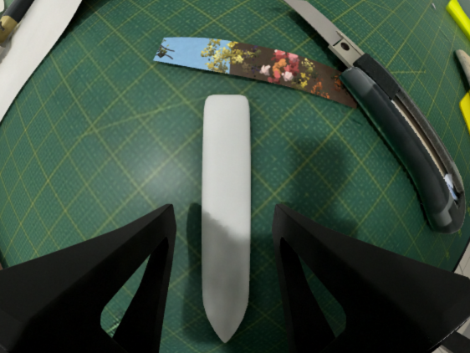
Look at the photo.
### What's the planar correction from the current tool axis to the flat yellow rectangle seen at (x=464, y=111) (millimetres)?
Move 227 mm right and 58 mm up.

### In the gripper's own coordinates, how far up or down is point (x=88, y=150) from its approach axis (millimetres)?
Shift 19 mm up.

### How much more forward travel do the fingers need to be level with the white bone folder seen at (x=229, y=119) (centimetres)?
3.3 cm ahead.

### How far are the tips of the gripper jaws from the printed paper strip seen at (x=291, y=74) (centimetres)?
Distance is 8.5 cm.

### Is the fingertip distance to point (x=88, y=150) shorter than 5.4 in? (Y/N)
Y

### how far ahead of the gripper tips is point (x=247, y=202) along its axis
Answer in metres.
That'd be 0.013 m.

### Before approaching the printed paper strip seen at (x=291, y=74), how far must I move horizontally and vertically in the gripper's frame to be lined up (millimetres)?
Move 38 mm right and 58 mm up.

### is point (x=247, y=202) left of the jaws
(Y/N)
N

